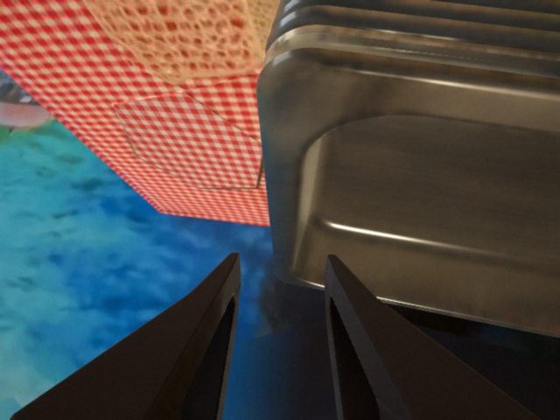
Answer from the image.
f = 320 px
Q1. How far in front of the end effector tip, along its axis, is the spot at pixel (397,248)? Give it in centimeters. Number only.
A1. 15.4

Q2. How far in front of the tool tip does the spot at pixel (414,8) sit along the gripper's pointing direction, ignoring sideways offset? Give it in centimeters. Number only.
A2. 1.3

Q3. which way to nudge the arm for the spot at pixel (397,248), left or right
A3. right

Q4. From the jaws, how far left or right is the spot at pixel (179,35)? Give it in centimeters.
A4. left: 6.8

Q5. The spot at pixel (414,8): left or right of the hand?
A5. right

